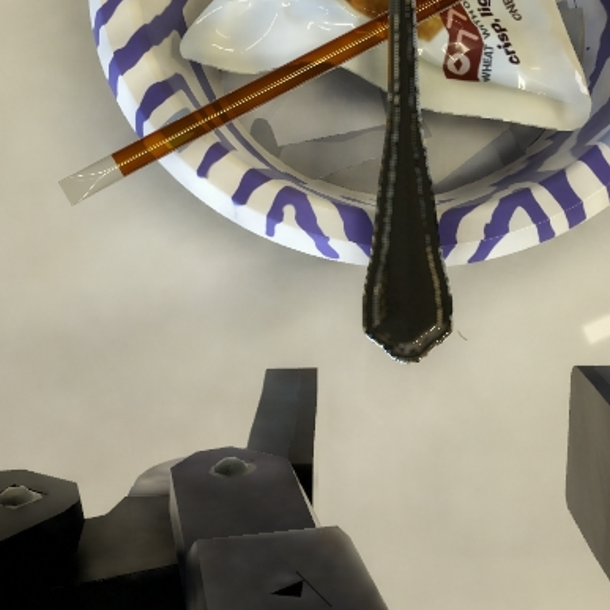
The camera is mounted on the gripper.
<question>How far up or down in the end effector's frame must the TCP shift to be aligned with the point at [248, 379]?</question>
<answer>Down by 1.0 inches</answer>
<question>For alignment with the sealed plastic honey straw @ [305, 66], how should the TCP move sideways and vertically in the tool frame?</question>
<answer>Left by 0.9 inches / up by 2.0 inches</answer>
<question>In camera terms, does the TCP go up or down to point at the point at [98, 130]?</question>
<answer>Up</answer>
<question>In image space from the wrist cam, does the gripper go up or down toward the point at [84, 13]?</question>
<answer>Up</answer>
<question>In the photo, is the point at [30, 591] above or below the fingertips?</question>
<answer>Below</answer>
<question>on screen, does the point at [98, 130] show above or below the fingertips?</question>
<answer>Above</answer>
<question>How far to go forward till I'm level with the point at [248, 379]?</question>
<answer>Approximately 4.0 inches</answer>
